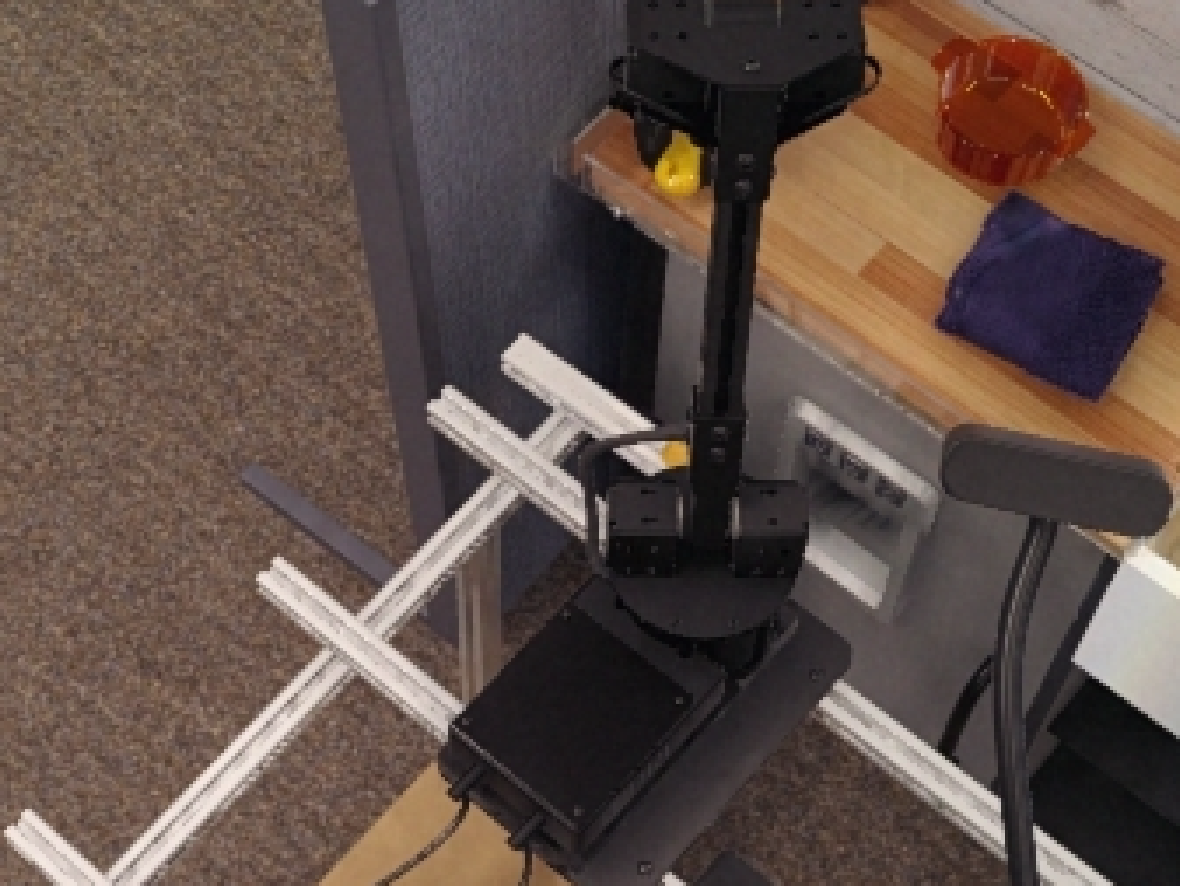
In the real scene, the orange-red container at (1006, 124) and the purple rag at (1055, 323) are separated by 15 centimeters, point to point.
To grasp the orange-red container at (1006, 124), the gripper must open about 9 centimeters.
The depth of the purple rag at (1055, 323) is 141 centimeters.
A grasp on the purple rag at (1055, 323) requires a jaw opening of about 11 centimeters.
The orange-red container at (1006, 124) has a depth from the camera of 149 centimeters.
